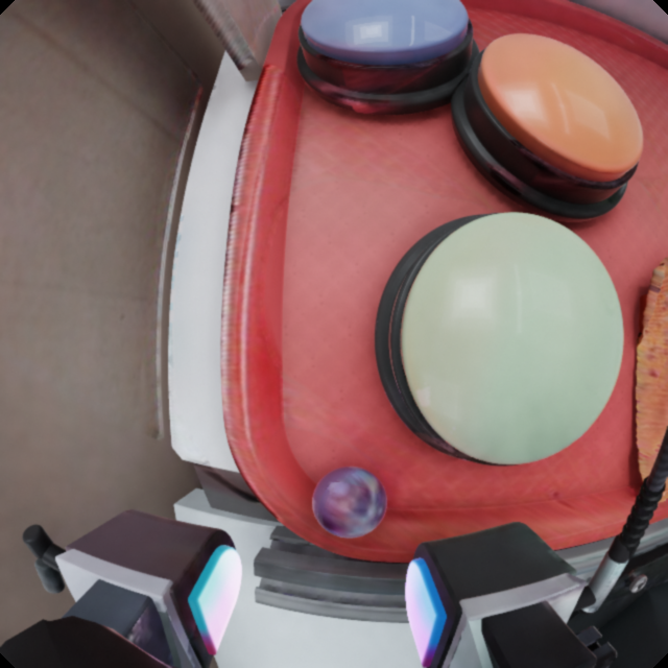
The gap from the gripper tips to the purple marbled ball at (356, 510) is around 2.3 centimetres.
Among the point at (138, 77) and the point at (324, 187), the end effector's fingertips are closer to the point at (324, 187).
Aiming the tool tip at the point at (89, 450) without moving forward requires 9.8 centimetres to the left and 1.0 centimetres up.
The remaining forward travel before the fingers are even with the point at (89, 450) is 3.0 centimetres.
